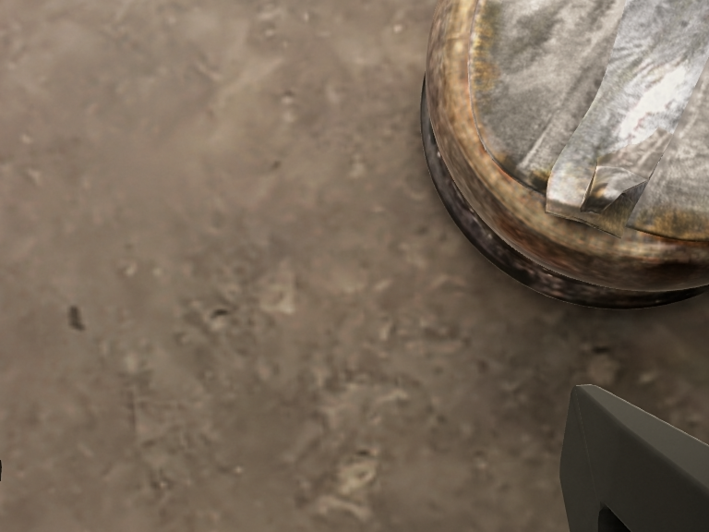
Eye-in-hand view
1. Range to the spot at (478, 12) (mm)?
254 millimetres
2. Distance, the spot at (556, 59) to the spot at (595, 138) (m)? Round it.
0.03 metres
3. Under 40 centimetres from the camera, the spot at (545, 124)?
yes
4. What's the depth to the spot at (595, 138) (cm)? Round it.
24 centimetres
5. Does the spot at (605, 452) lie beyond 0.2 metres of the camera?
no
